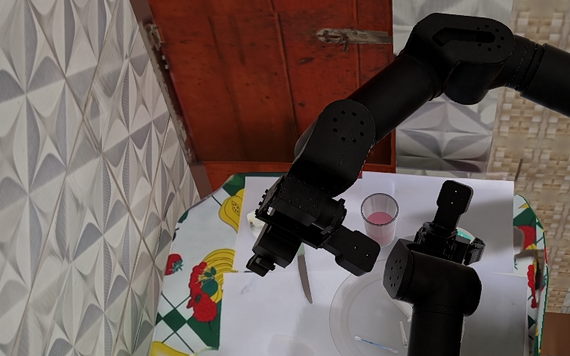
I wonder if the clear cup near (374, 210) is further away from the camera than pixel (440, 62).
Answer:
yes
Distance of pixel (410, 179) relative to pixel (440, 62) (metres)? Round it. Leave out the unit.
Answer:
0.6
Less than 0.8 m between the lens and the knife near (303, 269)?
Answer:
no
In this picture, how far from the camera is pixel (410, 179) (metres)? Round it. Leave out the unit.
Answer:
1.8
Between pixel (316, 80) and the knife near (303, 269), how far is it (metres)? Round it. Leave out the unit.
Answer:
0.4
